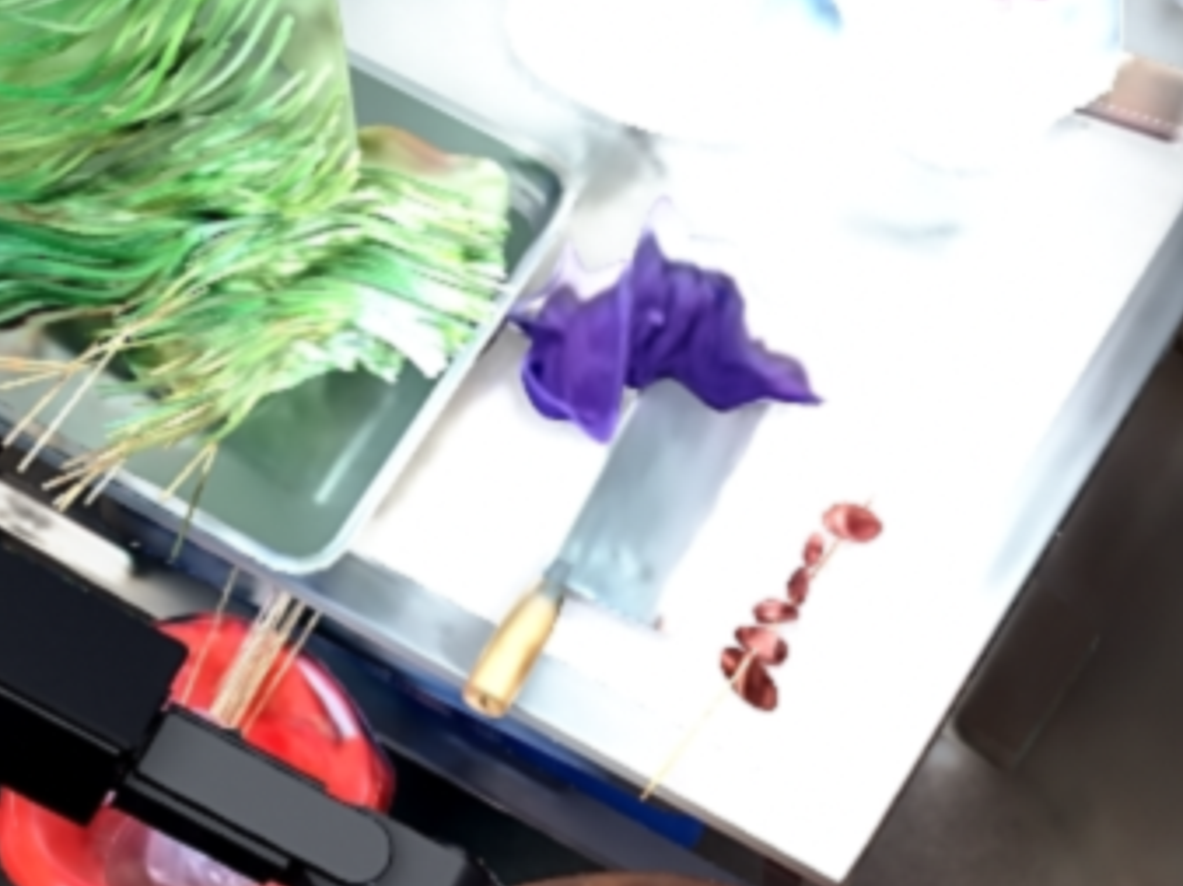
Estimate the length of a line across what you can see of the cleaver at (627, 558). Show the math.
Actual size ~ 9.7 cm
Endpoints: (567, 522), (692, 597)
Apparent size = sqrt((692 - 567)**2 + (597 - 522)**2) = 146 px
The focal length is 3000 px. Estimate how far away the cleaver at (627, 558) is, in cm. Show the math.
Depth = focal length * actual size / apparent size = 3000 * 9.7 / 146 = 199.3 cm
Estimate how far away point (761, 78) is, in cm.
200.7
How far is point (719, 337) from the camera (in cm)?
201.2
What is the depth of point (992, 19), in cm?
208.2
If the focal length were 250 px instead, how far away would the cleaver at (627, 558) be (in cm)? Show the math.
Depth = focal length * actual size / apparent size = 250 * 9.7 / 146 = 16.6 cm
